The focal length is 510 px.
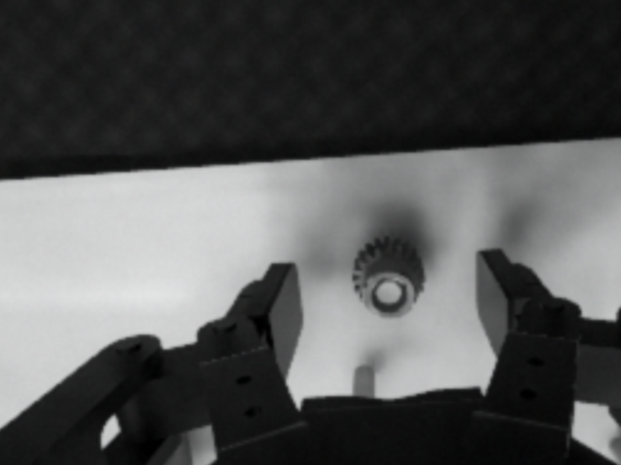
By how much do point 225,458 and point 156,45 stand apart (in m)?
0.128

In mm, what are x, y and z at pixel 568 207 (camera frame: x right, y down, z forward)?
(80, -8, 150)

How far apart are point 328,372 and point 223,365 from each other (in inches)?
3.69

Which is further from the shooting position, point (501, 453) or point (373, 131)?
point (373, 131)

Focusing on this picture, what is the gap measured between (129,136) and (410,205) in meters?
0.088

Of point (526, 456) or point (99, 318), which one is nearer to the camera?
point (526, 456)

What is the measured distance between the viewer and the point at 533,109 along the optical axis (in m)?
0.149

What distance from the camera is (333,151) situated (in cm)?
16.1

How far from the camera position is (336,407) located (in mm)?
86

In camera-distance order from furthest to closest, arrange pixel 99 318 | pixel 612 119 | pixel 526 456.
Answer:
pixel 99 318
pixel 612 119
pixel 526 456

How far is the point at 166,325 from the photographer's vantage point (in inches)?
7.08

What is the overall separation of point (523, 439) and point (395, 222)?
0.103m

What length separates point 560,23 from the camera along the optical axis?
140 mm

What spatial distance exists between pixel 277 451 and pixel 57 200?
0.435 ft

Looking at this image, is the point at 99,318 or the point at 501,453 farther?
the point at 99,318

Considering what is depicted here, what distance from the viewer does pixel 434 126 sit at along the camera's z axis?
0.154 meters

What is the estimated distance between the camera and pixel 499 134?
152 mm

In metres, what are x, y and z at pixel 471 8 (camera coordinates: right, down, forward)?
(0.047, -0.064, 0.143)

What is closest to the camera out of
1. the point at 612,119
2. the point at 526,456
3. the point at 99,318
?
the point at 526,456

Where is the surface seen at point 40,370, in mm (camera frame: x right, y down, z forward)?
(-90, 48, 191)

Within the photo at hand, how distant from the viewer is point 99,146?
170mm

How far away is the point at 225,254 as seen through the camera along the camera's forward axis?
16.9cm

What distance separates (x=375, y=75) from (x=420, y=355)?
0.093 metres
